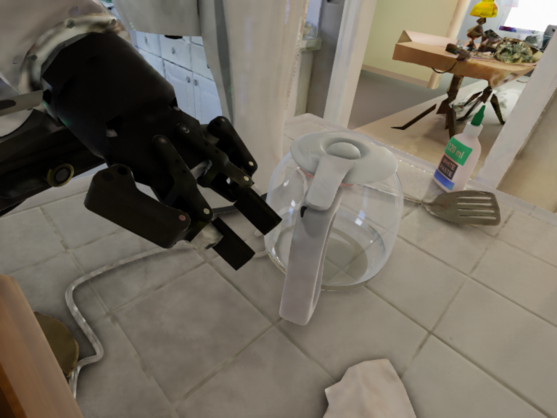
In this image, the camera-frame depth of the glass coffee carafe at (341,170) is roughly 10.7 inches.
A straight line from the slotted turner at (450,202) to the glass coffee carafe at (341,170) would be 12.1 inches long.
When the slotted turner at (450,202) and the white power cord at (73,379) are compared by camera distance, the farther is the slotted turner.
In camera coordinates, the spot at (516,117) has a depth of 50.7 inches.
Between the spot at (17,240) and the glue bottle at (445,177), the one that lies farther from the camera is the glue bottle at (445,177).
